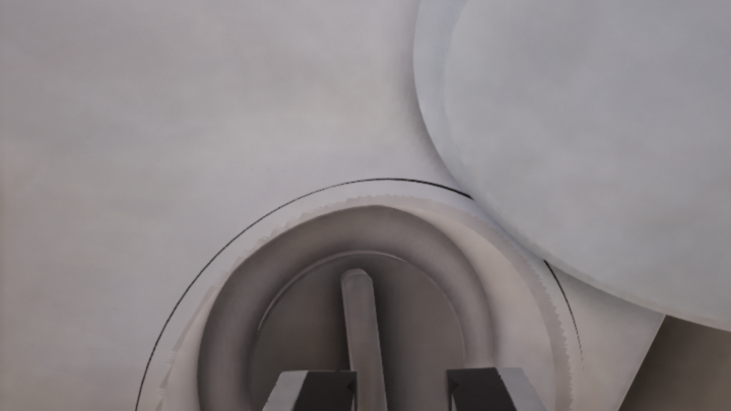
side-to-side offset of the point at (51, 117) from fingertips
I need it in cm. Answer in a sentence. Measured sideways from the fingers, the position of the point at (51, 117) is 7.5 cm left.
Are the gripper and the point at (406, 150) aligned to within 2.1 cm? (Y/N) N
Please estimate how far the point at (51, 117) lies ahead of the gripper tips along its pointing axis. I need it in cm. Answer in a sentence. Projected onto the approach axis, the distance from the fingertips to the point at (51, 117) comes to 0.5 cm.
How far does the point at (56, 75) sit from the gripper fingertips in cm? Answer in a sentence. From the fingertips, the distance to the point at (56, 75) comes to 10.0 cm.
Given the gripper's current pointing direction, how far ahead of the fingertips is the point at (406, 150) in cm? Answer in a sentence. Ignoring sideways offset, the point at (406, 150) is ahead of the fingertips along the gripper's pointing direction by 2.4 cm.
